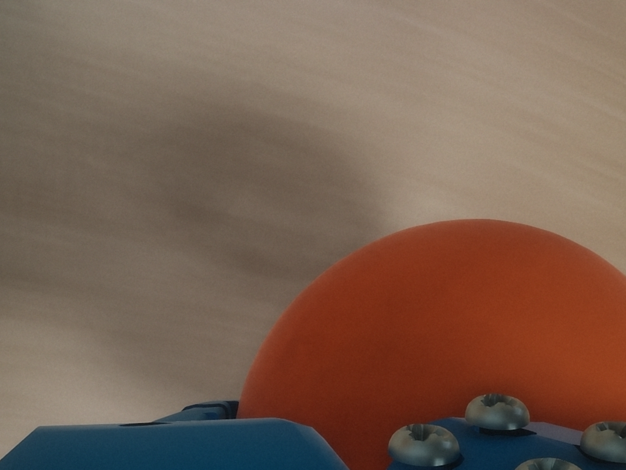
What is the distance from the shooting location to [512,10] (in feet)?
0.677

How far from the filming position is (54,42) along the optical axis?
0.167 metres

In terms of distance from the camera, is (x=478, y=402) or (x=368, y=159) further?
(x=368, y=159)

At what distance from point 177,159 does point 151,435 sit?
0.121m

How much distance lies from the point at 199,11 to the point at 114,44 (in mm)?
20

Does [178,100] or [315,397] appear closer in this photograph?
[315,397]

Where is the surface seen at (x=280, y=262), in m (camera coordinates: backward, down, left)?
(-0.191, 0.006, 0.008)

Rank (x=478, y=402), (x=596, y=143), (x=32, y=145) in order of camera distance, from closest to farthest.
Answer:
(x=478, y=402)
(x=32, y=145)
(x=596, y=143)

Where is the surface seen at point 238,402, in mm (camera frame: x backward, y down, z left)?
(-142, 29, 13)

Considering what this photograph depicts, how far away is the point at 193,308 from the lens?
0.185m

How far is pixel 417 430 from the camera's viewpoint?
6.0cm

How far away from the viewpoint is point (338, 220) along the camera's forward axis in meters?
0.195

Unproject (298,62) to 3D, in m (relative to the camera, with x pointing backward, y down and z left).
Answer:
(-0.187, -0.039, 0.003)

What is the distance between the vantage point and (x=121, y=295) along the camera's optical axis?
7.01 inches

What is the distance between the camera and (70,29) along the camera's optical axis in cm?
16.8

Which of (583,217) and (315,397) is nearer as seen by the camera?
(315,397)

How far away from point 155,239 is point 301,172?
3.7 centimetres

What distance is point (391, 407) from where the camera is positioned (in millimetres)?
104

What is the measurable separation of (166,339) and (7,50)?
0.226 ft

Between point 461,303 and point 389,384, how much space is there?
0.58 inches

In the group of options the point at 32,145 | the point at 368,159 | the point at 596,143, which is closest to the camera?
the point at 32,145

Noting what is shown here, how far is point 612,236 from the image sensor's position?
0.227 metres

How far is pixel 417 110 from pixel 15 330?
10.4 centimetres
